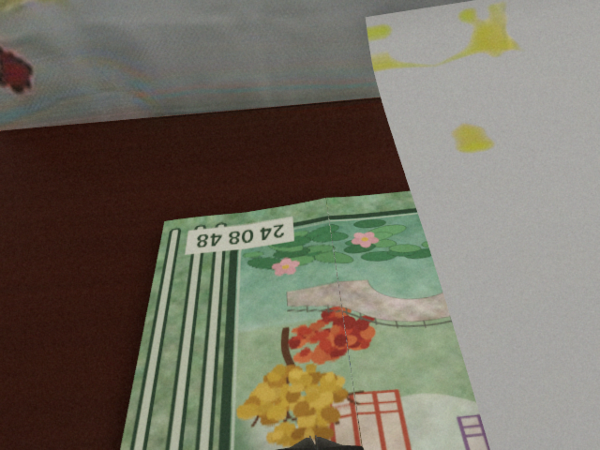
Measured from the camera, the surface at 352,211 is 32.9 centimeters away.
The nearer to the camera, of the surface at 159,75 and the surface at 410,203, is the surface at 410,203.
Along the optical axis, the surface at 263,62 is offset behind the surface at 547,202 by 17.6 centimeters.
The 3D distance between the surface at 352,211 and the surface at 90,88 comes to 22.1 centimeters.
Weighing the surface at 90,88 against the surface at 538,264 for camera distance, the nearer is the surface at 538,264.
